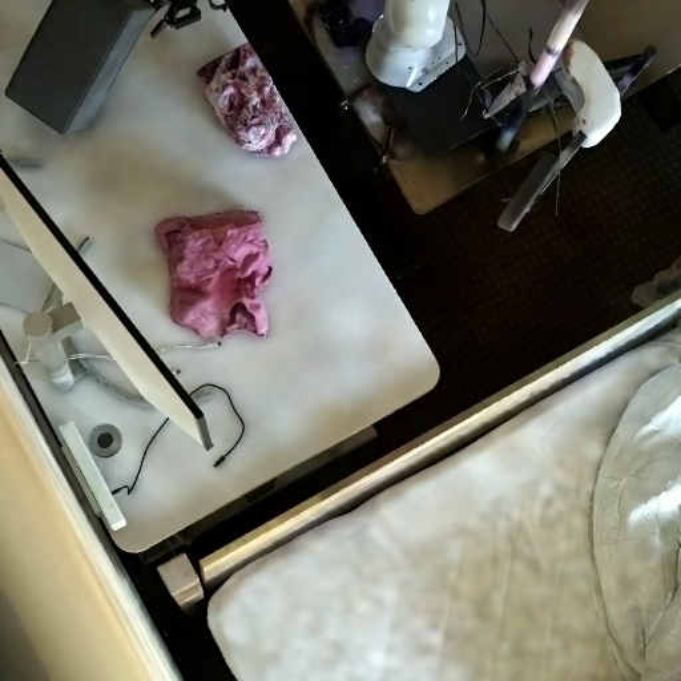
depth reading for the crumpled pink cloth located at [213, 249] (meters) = 2.67
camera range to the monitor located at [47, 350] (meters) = 2.34
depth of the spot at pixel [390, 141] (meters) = 3.02
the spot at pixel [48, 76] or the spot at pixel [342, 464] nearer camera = spot at pixel [48, 76]
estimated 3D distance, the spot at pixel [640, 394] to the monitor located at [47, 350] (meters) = 1.37
